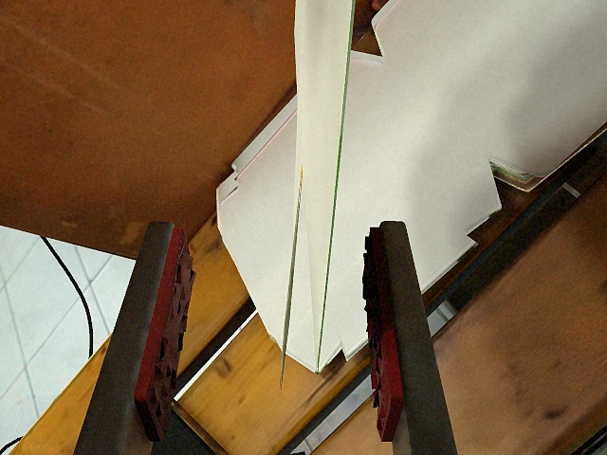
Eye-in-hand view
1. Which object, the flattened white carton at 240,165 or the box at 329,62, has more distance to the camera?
Farther: the flattened white carton
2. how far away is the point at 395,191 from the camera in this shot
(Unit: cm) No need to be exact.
Approximately 36 centimetres.
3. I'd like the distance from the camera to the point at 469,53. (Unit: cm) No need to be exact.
Approximately 35 centimetres.
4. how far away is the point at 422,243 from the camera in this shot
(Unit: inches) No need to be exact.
About 13 inches.
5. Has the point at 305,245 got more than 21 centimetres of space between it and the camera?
yes
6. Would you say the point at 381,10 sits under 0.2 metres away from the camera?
no
